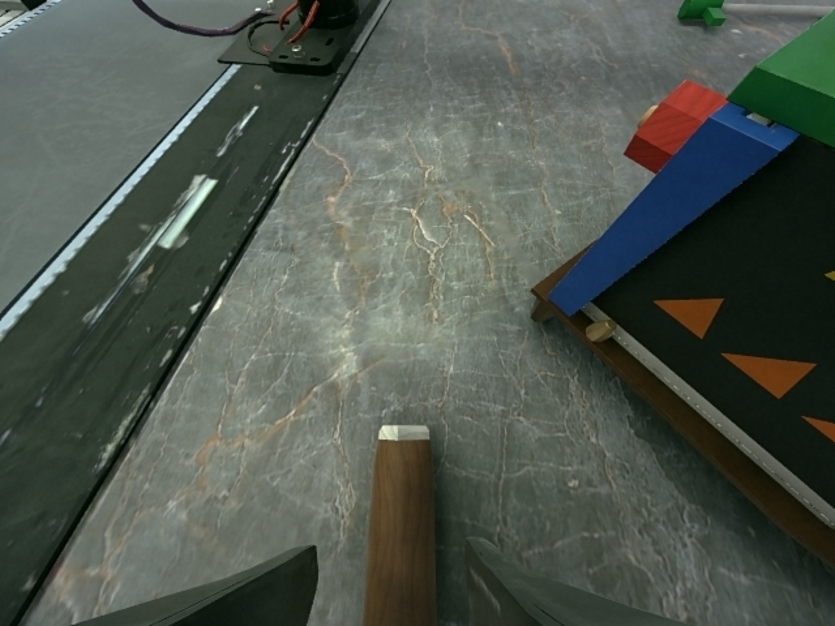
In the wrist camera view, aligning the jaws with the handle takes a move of 2 mm to the left and 23 mm down.
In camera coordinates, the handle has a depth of 98 mm.
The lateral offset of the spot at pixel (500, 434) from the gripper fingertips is 50 mm to the right.
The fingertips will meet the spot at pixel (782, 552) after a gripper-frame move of 164 mm to the right, 41 mm down and 30 mm forward.
